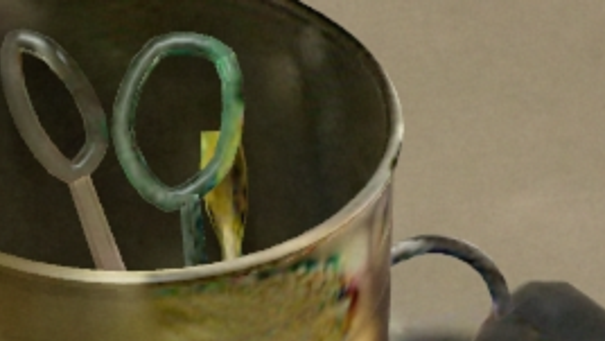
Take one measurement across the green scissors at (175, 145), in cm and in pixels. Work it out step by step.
True size ~ 2.9 cm
Edges: (111, 128), (232, 161)
Size in the image = sqrt((232 - 111)**2 + (161 - 128)**2) = 125 px
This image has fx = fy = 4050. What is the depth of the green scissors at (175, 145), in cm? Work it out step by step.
Distance from the camera = focal length * true size / size in the image = 4050 * 2.9 / 125 = 94.0 cm
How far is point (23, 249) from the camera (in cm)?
98.3
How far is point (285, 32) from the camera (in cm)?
93.7
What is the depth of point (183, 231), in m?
0.949
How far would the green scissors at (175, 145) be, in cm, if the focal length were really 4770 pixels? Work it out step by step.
Distance from the camera = focal length * true size / size in the image = 4770 * 2.9 / 125 = 110.7 cm
